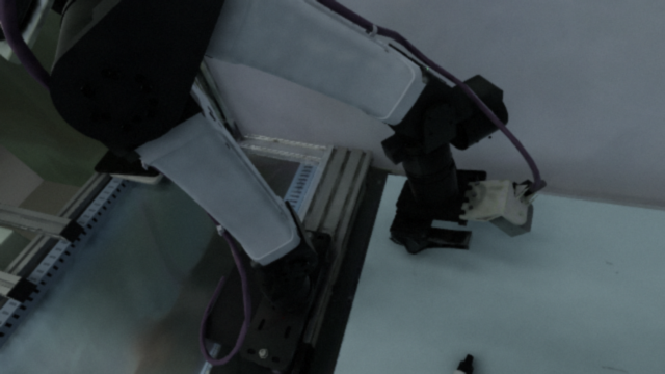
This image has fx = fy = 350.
Could you estimate how far the spot at (292, 322) is from the camera?
(A) 18.5 inches (B) 37.7 inches (C) 26.4 inches (D) 13.0 inches
Answer:
(A) 18.5 inches
The spot at (49, 250) — depth?
(A) 24.5 inches (B) 49.0 inches (C) 97.9 inches (D) 12.3 inches
Answer:
(A) 24.5 inches
Estimate how far the spot at (286, 252) lies from the spot at (292, 322) in the physical scene.
(A) 3.8 inches (B) 5.7 inches
Answer:
(B) 5.7 inches
Give me the range from the camera to the spot at (369, 50).
(A) 5.0 inches (B) 10.3 inches (C) 21.3 inches
Answer:
(B) 10.3 inches
How far is the spot at (49, 250) away from the spot at (198, 369)?
(A) 7.0 inches (B) 14.8 inches (C) 3.3 inches
Answer:
(B) 14.8 inches
Who's farther from the camera here, the spot at (286, 252) or the spot at (215, 255)?
(A) the spot at (286, 252) (B) the spot at (215, 255)
Answer:
(B) the spot at (215, 255)
Quick sanity check: the spot at (198, 369) more than 7.7 inches out from the camera?
(A) Yes (B) No
Answer:
(A) Yes
